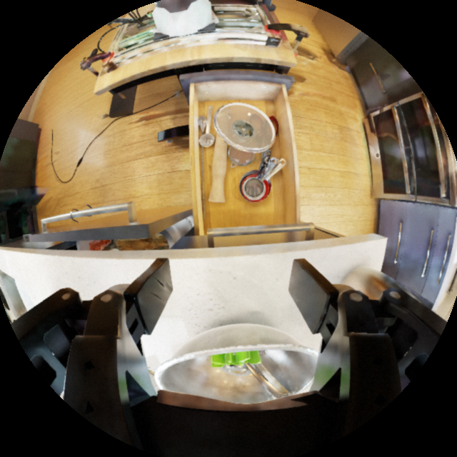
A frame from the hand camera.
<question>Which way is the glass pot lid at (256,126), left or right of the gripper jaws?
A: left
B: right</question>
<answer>B</answer>
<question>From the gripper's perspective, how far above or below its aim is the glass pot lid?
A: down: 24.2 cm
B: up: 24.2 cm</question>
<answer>B</answer>
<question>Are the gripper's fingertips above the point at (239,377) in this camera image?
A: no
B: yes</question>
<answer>B</answer>
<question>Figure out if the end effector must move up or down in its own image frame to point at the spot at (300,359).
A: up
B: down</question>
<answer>B</answer>
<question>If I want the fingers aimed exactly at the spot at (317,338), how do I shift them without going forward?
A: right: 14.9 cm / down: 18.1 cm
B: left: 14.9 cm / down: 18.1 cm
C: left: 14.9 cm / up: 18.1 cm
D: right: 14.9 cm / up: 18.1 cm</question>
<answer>A</answer>
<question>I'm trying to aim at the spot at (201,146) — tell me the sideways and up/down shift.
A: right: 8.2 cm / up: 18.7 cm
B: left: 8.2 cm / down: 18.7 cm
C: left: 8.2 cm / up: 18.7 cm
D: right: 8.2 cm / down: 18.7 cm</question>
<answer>C</answer>
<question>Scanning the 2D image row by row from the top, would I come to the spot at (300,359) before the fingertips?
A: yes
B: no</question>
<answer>B</answer>
